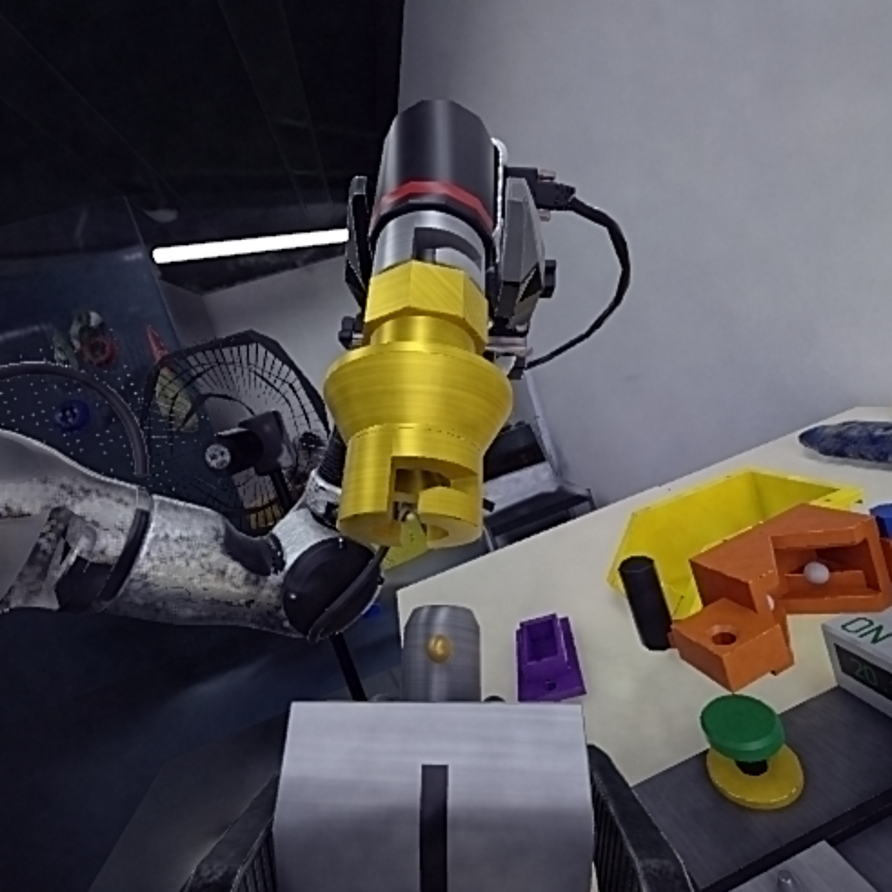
The purple rectangular socket is to the right of the end effector, true? Answer in JSON.
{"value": true}
Forward gap along the tool axis between gripper tips and the black faceted cylinder located at (424, 146) in centimeters? Round it. Answer in JSON.
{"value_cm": 8}
The yellow stepped cylinder located at (422, 322): nearer than 5 centimeters to the end effector's fingertips? Answer in JSON.
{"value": false}
Move the jaws to point at the black faceted cylinder located at (424, 146): how far each way in centimeters? Round it. Answer in JSON. Use signs: + is right and down.
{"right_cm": -1, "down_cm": -12}
Along the approach vector, what's the offset from the TCP to the purple rectangular socket in centimeters? Round it. Answer in JSON.
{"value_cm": 30}
